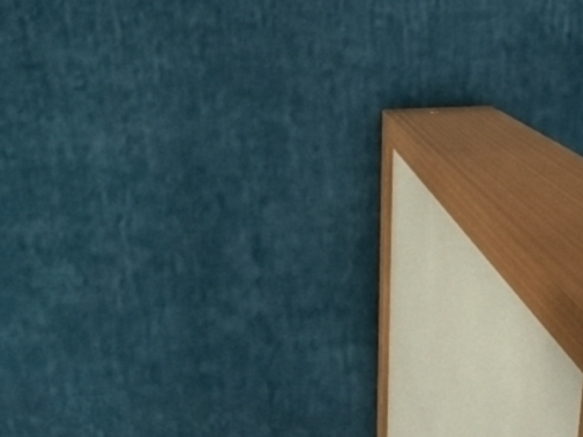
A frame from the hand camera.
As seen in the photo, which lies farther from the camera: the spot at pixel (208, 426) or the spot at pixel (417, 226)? the spot at pixel (208, 426)
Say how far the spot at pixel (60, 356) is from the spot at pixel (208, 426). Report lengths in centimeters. 7.7 centimetres
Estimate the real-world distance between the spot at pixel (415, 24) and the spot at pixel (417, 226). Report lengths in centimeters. 9.3 centimetres
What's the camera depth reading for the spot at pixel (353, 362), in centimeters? 39.6 centimetres
